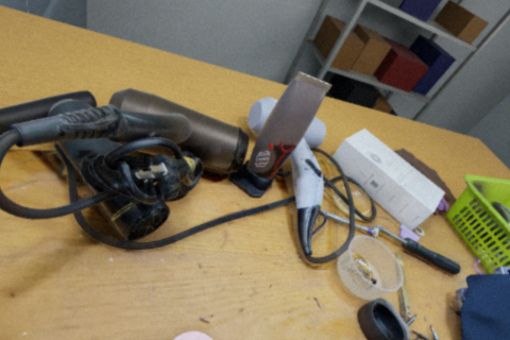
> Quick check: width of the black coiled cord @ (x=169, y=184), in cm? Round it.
Close to 5 centimetres.
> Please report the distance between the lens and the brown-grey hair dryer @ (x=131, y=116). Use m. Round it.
Around 0.21 metres.
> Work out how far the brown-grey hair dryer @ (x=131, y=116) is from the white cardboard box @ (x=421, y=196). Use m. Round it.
About 0.41 metres apart.
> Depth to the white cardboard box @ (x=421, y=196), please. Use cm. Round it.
Looks like 45 centimetres.
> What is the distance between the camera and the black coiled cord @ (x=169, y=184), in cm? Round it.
Its depth is about 22 centimetres.
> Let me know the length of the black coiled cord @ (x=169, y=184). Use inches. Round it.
Probably 5 inches.
